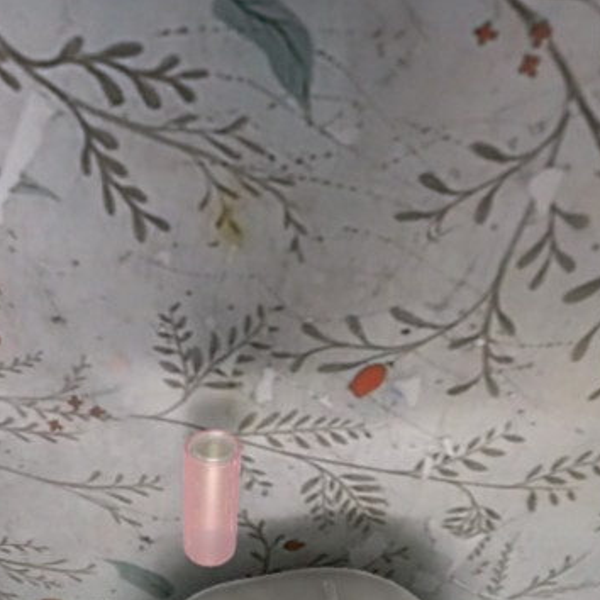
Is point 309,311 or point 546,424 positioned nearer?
point 309,311

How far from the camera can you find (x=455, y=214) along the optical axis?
0.360 feet

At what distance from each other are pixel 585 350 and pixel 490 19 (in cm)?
7.8

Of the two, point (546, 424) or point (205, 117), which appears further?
point (546, 424)

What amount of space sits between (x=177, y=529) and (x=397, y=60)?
5.20 inches

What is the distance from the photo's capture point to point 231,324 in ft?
0.360

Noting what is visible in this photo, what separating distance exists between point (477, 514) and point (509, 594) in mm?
38

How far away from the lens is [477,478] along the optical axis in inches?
5.34

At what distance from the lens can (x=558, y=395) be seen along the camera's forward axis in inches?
5.10

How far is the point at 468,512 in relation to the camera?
0.140m

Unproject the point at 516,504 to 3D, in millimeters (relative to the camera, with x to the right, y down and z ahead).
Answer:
(60, 61, 141)

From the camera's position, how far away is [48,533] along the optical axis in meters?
0.122

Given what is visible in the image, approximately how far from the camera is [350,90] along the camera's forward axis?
9.8cm

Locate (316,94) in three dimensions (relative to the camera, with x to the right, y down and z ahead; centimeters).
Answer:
(0.1, -4.0, 9.7)

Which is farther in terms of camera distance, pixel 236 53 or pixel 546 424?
pixel 546 424

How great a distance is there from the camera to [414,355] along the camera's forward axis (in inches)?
4.72

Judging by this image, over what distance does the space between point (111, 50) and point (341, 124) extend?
4.8cm

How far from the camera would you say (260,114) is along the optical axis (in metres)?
0.097

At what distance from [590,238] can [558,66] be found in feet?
0.120

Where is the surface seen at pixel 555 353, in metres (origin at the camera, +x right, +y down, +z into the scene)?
(0.060, 0.015, 0.125)

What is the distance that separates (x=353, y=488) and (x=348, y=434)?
19 mm
